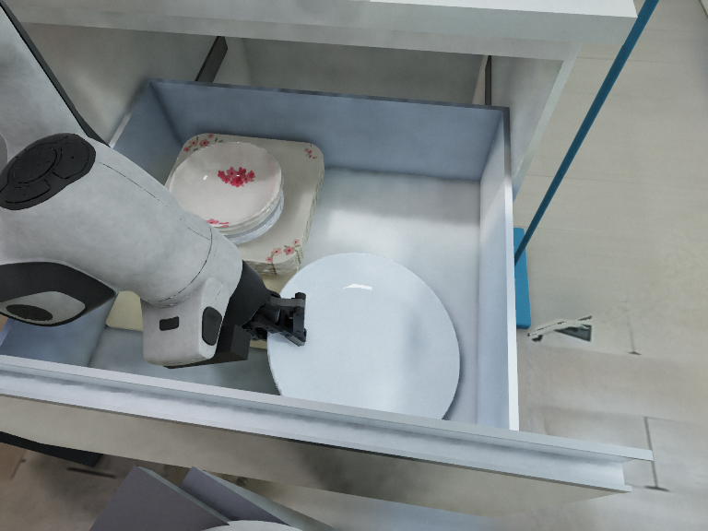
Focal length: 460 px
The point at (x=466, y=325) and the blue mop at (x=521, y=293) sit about 59.0 centimetres from each other.
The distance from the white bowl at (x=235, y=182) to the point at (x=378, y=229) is 23.7 centimetres.
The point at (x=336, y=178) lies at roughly 81.4 centimetres from the camera.
